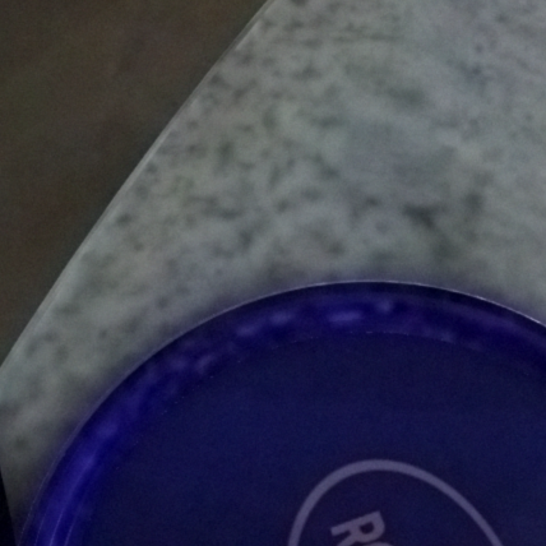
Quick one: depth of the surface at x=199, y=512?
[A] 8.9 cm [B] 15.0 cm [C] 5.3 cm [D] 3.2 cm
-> B
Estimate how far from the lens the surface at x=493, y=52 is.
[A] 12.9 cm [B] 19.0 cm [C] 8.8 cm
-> B
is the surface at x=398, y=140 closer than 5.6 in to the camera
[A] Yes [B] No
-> B
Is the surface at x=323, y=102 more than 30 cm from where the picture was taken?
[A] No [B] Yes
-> A
